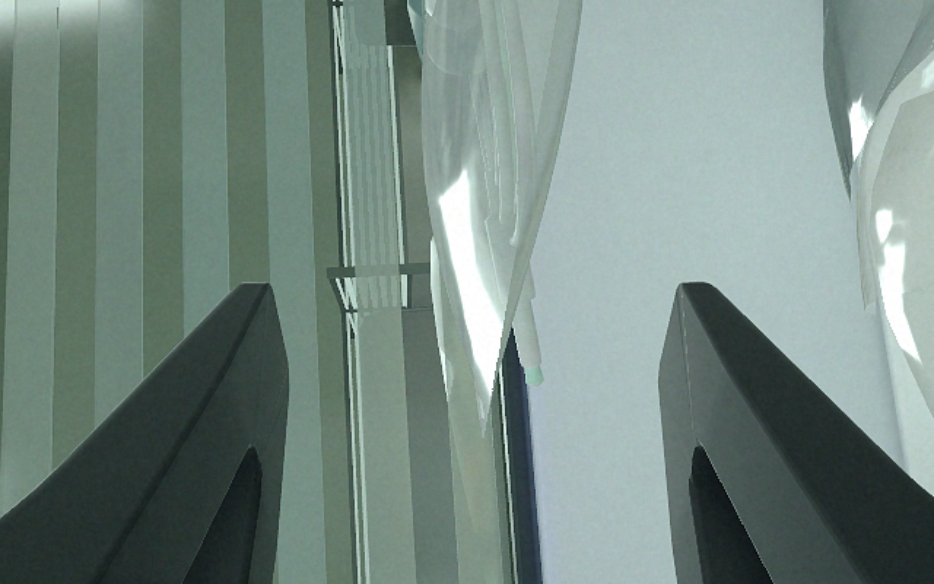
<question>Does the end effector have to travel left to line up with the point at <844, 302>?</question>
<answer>no</answer>
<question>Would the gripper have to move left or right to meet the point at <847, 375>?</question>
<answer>right</answer>
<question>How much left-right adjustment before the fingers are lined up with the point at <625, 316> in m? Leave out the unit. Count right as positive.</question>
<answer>0.055</answer>
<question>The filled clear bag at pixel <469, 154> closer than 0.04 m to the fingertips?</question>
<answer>yes</answer>
